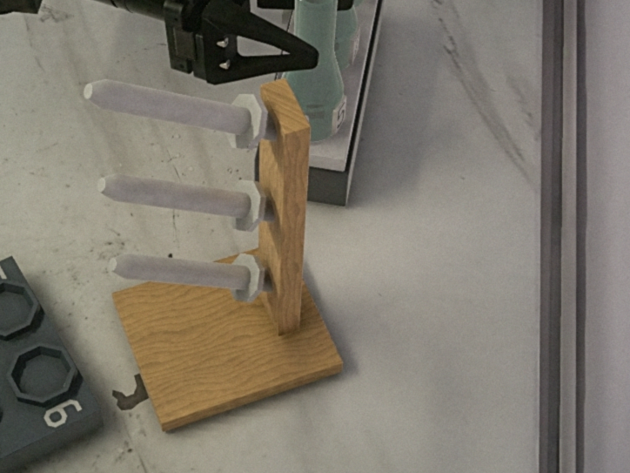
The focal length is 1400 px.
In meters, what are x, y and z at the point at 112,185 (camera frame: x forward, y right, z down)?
(0.787, -0.114, -0.028)

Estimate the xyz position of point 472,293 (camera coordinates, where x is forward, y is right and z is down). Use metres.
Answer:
(1.006, 0.112, 0.040)

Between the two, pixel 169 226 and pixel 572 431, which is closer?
pixel 572 431

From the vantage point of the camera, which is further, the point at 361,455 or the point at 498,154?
the point at 498,154

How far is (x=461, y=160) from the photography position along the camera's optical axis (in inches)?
42.36

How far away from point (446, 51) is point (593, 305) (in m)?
0.26

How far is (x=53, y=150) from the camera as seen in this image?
106.6 centimetres

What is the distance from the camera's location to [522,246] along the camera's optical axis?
1.03 m

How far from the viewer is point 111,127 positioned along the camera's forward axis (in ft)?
3.55

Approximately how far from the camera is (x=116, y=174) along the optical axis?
79.3 cm

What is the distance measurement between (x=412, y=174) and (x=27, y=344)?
0.32m

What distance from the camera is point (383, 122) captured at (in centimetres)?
109.5

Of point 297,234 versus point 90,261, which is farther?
point 90,261

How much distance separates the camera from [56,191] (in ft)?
3.43

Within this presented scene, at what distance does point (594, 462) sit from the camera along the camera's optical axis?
0.92 metres

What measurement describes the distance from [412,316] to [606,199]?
16.2cm

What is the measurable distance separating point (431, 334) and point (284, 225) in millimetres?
180
